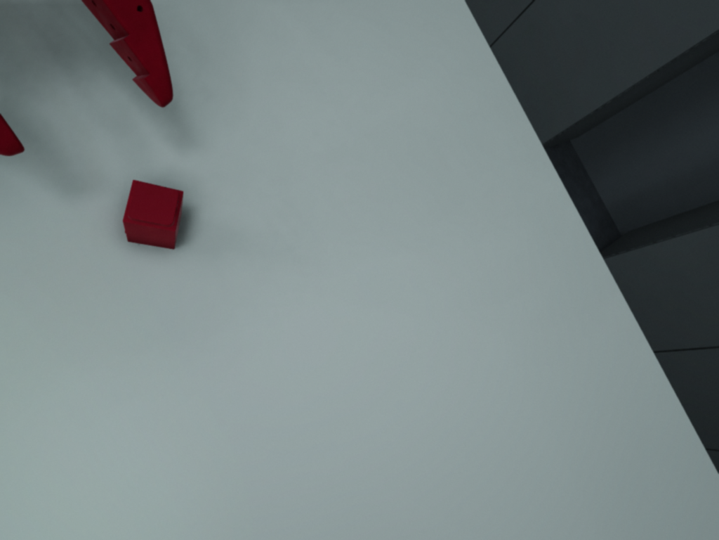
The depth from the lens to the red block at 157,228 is 12.5 centimeters.
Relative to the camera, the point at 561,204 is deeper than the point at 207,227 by 12.1 centimeters.
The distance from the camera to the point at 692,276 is 122.8 centimeters.
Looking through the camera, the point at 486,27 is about 146.6 centimeters away.
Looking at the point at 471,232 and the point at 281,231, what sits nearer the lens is the point at 281,231.
